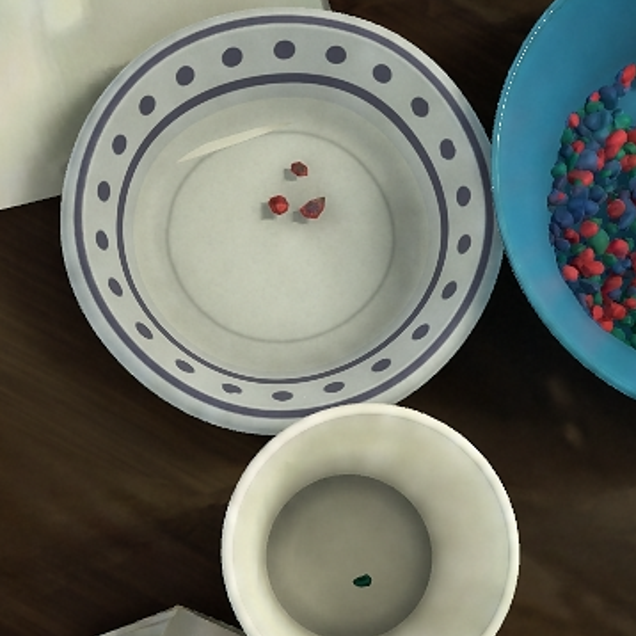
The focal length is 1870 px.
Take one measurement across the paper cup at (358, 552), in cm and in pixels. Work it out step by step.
Actual size ~ 8.9 cm
Edge pixels: (222, 552), (518, 552)
Size in the image = 518 - 222 = 296 px
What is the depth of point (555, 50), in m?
0.66
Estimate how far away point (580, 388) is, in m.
0.69
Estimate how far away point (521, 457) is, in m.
0.69
